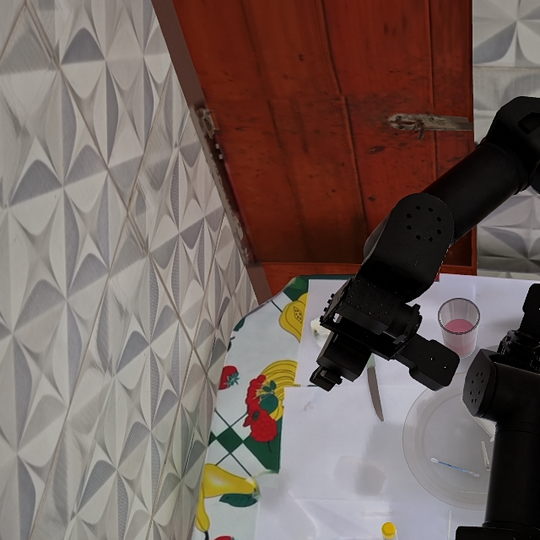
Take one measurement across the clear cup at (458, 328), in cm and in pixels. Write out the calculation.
Physical span: about 6.1 cm
Endpoints: (440, 328), (478, 328)
Span in the image = 478 - 440 = 38 px
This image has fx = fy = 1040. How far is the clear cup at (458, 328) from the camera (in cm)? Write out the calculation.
Distance from the camera = focal length * physical span / span in the image = 1040 * 6.1 / 38 = 166.9 cm
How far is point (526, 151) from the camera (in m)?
1.285
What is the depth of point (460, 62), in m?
1.491
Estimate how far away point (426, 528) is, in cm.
159.9
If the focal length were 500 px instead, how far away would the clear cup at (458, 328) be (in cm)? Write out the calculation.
Distance from the camera = focal length * physical span / span in the image = 500 * 6.1 / 38 = 80.3 cm
